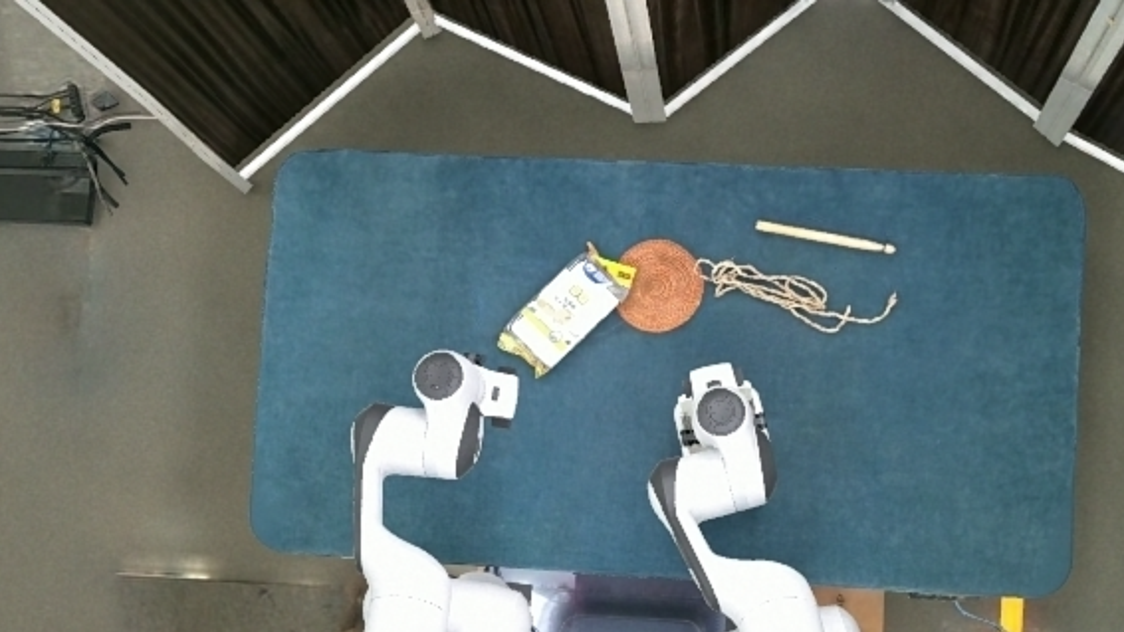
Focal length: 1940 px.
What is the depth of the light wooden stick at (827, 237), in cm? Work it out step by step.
Real size ≈ 23.5 cm
Opposite edges: (757, 225), (895, 250)
Apparent size = √((895 − 757)² + (250 − 225)²) = 140 px
Depth = focal length × real size ÷ apparent size = 1940 × 23.5 ÷ 140 = 325.6 cm
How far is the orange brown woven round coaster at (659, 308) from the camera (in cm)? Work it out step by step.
Real size ≈ 15.9 cm
Opposite edges: (660, 240), (660, 332)
Apparent size = 332 − 240 = 92 px
Depth = focal length × real size ÷ apparent size = 1940 × 15.9 ÷ 92 = 335.3 cm
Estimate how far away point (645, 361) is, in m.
3.304
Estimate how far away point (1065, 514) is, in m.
3.206
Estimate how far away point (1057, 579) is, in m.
3.196
